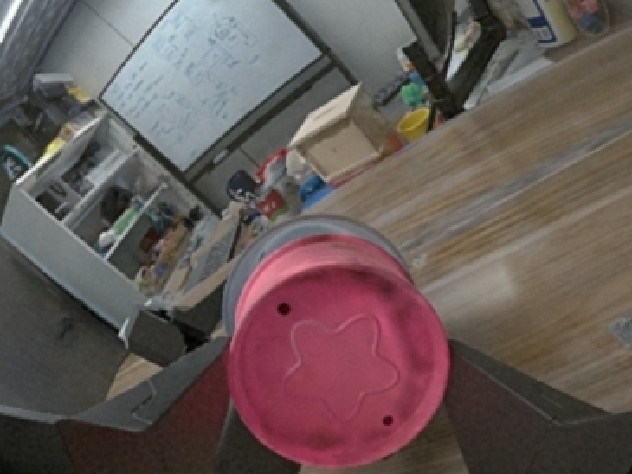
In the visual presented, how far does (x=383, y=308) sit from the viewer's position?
0.100 meters

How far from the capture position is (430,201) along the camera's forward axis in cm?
48.0

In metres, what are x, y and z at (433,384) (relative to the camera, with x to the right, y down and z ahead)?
(0.033, 0.040, 0.100)

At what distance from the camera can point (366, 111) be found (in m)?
0.739

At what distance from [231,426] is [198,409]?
0.097 metres

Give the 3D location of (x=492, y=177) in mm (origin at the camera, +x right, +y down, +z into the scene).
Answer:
(206, -76, 429)

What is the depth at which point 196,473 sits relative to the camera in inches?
2.72

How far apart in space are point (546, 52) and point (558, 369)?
2.739 feet

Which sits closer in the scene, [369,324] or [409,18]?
[369,324]

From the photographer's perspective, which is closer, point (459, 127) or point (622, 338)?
point (622, 338)

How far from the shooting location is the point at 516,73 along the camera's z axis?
2.034 feet

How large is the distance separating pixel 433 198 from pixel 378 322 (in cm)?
40.9

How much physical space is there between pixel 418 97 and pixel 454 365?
1016 mm

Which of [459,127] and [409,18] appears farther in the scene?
[409,18]

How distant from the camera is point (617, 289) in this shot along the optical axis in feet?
0.757

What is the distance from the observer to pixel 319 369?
10.0 centimetres

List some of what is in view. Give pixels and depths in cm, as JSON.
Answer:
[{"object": "wooden box", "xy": [345, 137], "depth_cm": 72.4}, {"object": "small pink cup", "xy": [316, 300], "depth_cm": 9.9}]

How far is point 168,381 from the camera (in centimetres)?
7.0
